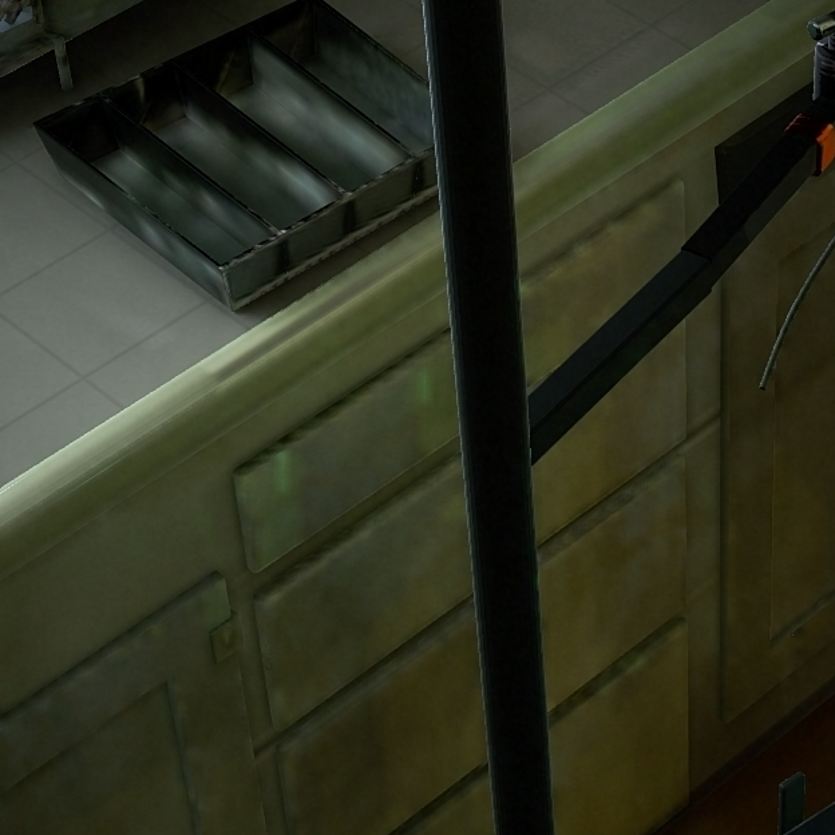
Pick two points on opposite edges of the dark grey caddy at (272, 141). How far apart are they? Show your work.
True size ≈ 24.1 cm
Endpoints: (120, 223), (410, 67)
Apparent size = √((410 - 120)² + (223 - 67)²) = 329 px
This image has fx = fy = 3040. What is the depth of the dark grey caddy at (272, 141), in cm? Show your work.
Depth = focal length · true size / apparent size = 3040 · 24.1 / 329 = 222.7 cm
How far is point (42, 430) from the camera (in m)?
1.992
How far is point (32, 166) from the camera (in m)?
2.184
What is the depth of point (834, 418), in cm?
270.6
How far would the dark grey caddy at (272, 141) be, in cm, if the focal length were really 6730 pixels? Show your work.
Depth = focal length · true size / apparent size = 6730 · 24.1 / 329 = 493.0 cm
